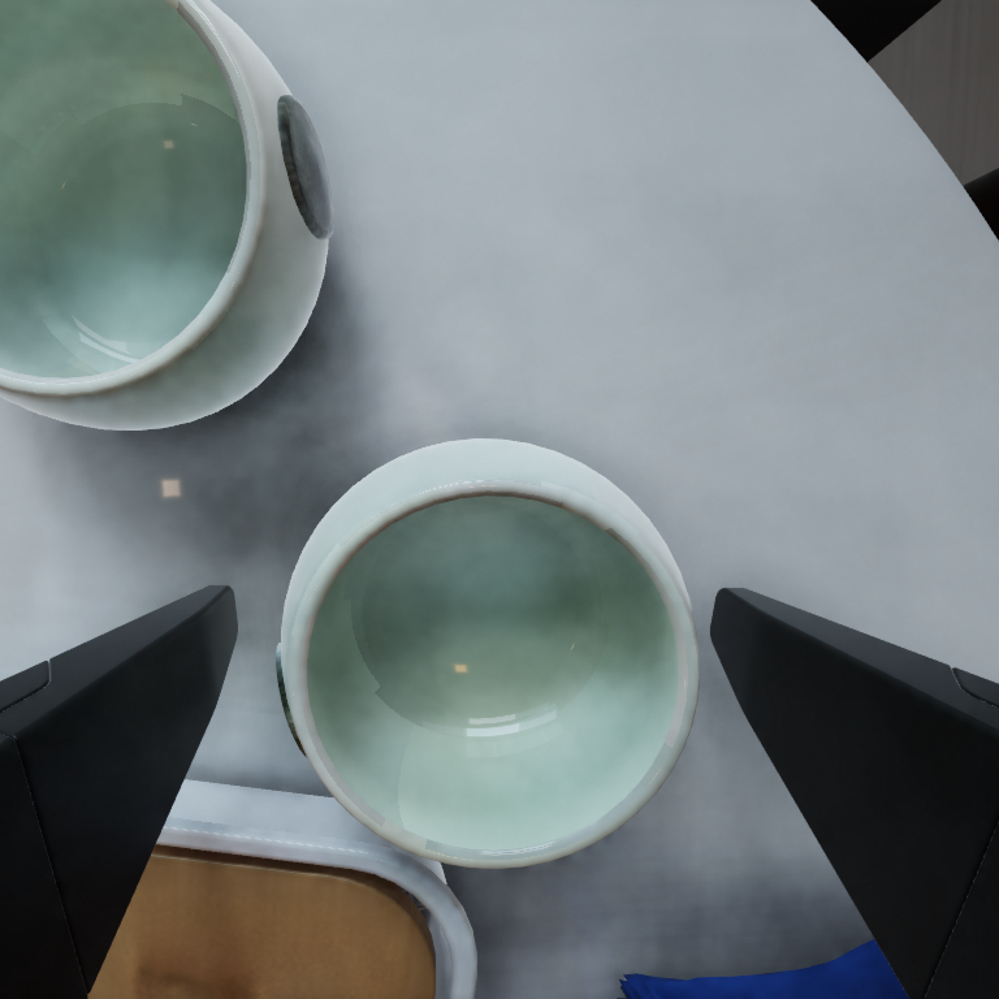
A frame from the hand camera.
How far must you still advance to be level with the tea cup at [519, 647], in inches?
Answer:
About 0.3 in.
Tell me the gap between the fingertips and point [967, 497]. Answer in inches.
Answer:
About 4.0 in.
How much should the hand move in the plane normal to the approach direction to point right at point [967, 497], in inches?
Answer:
3.8 in right, then 0.7 in up.
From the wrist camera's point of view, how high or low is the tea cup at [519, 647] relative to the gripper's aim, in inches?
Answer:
0.5 in down.
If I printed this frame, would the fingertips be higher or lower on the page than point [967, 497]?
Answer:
Lower.
